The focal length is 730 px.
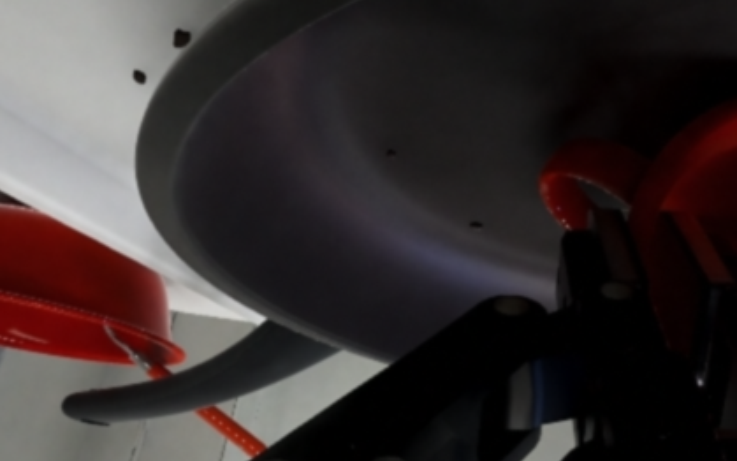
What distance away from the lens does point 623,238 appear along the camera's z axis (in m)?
0.14

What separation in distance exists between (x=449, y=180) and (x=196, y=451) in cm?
136.9

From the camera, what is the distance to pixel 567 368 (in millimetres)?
115

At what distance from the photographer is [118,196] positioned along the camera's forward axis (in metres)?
0.31

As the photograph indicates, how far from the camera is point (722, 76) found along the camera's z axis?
166 mm

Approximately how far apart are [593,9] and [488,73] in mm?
37

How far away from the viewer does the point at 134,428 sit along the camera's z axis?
1.53 metres

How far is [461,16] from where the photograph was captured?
16.6cm

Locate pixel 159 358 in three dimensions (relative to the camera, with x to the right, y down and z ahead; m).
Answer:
(-0.119, 0.074, 0.449)

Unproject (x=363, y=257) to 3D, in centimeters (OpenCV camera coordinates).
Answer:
(-0.1, 1.0, 27.2)

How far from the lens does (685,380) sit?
89 mm

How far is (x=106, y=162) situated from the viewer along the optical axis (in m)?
0.30

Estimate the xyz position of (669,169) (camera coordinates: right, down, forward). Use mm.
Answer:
(66, -13, 151)

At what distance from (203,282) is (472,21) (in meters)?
0.23

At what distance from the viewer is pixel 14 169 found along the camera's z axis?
0.880ft

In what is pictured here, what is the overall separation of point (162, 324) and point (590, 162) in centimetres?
28.4

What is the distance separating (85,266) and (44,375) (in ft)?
3.76
